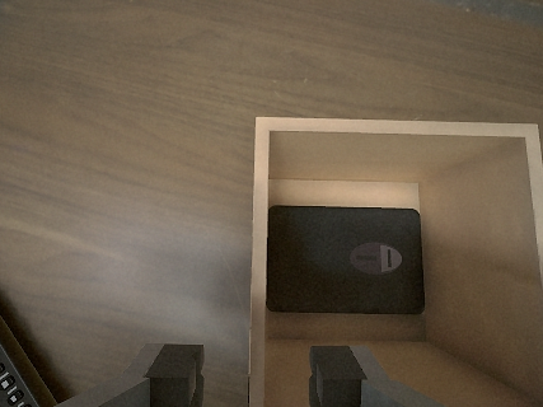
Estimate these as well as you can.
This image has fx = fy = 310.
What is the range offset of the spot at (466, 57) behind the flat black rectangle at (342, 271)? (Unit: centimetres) around 3.5 cm
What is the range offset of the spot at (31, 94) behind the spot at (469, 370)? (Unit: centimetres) around 6.5 cm
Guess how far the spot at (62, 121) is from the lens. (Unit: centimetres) around 21.1 cm
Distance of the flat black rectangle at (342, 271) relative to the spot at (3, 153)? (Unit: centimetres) around 24.0 cm
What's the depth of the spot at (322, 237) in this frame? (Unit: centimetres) around 19.7 cm
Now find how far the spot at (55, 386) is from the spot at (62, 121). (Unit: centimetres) around 17.1 cm
